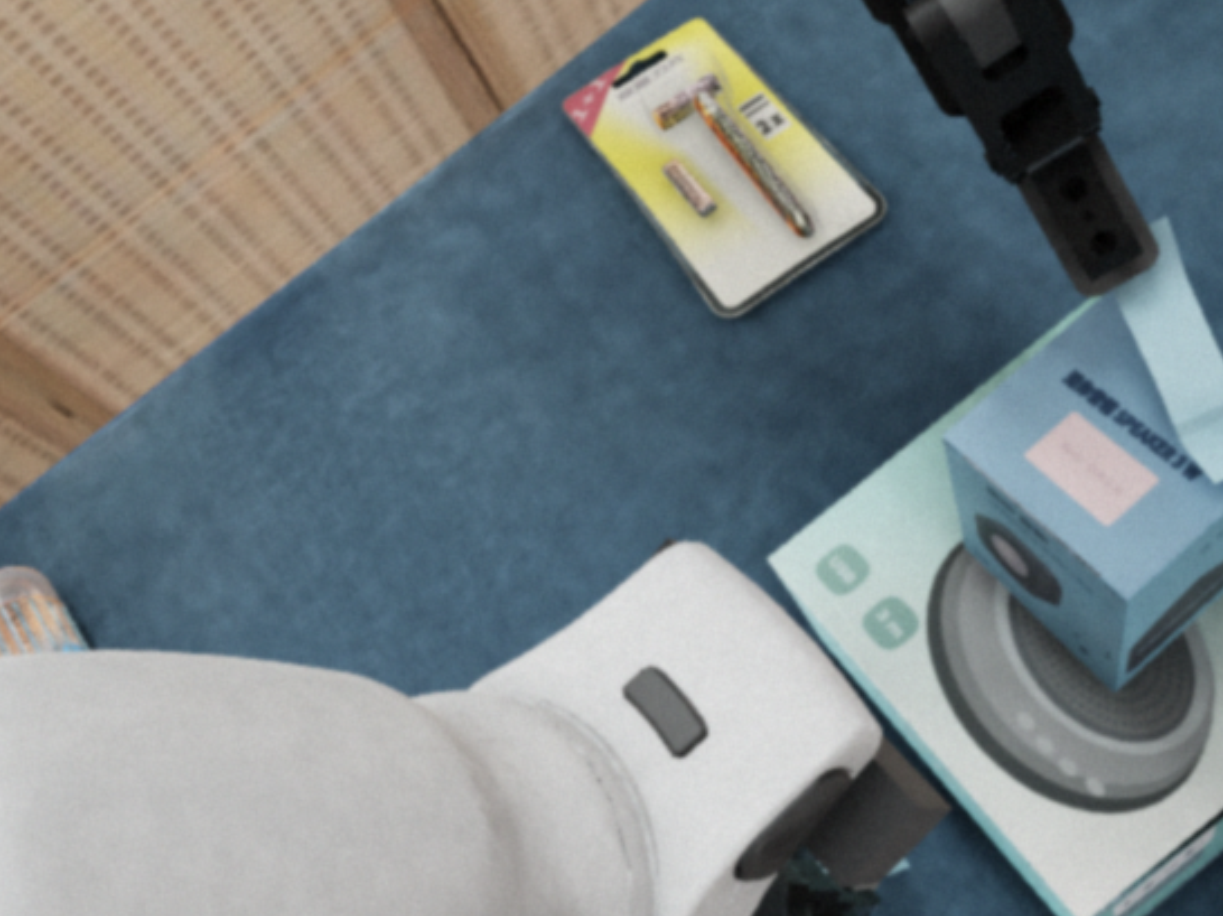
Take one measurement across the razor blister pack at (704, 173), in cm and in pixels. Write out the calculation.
Actual size: about 9.9 cm
Edges: (646, 217), (792, 107)
Size in pixels = sqrt((792 - 646)^2 + (217 - 107)^2) = 183 px
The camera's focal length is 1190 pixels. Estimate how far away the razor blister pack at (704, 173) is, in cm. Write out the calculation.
Distance from the camera = focal length * actual size / size in pixels = 1190 * 9.9 / 183 = 64.4 cm
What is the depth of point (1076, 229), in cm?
29.9
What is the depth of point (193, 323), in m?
1.147
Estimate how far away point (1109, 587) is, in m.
0.316
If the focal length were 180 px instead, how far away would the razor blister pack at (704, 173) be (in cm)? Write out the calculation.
Distance from the camera = focal length * actual size / size in pixels = 180 * 9.9 / 183 = 9.7 cm
